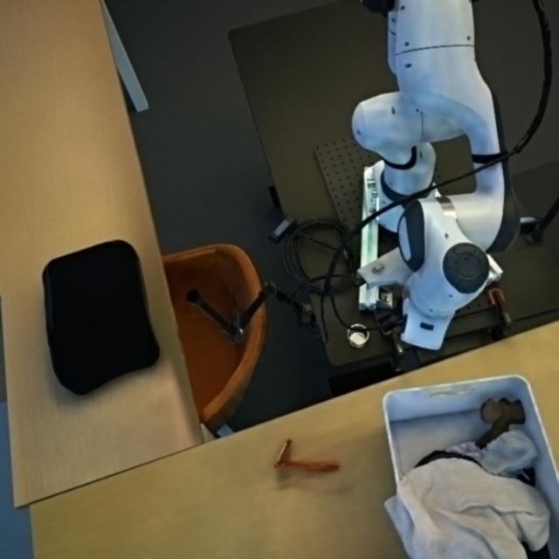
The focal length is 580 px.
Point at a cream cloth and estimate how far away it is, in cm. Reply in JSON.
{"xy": [442, 514], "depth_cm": 106.3}
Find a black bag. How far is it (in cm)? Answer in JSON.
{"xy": [102, 348], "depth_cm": 136.1}
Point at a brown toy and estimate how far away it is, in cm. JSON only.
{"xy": [506, 414], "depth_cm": 118.9}
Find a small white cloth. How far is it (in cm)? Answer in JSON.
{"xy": [506, 447], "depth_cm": 116.3}
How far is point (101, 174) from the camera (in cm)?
176.0
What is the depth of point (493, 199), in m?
0.883
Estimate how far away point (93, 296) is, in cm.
139.6
